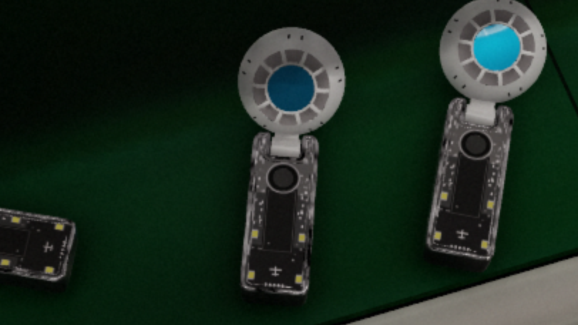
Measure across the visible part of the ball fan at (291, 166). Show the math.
True size ≈ 16.7 cm
Opposite edges: (291, 27), (291, 306)
Size in the image = 306 − 27 = 279 px
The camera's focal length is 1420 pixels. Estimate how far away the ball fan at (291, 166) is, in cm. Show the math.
Depth = focal length × true size / size in the image = 1420 × 16.7 / 279 = 85.0 cm
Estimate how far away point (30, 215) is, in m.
0.860
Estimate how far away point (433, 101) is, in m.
0.921
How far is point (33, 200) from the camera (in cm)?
89.5
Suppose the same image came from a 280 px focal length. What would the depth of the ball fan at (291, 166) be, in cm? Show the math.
Depth = focal length × true size / size in the image = 280 × 16.7 / 279 = 16.8 cm
